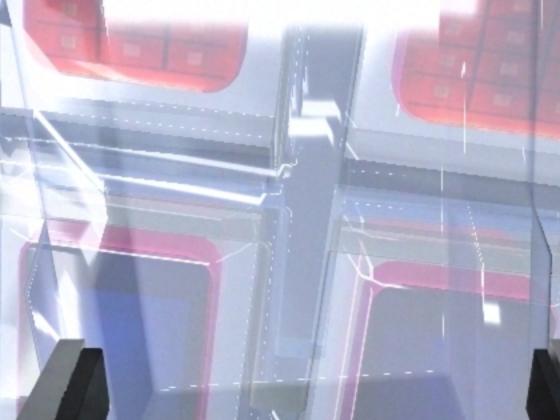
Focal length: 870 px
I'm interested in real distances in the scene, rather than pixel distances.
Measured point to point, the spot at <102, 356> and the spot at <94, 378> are 0.6 cm apart.
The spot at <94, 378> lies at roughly 13.2 cm from the camera.
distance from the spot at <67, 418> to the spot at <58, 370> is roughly 1.1 cm
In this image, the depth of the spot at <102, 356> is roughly 13.8 cm.
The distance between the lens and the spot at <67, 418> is 12.3 cm.
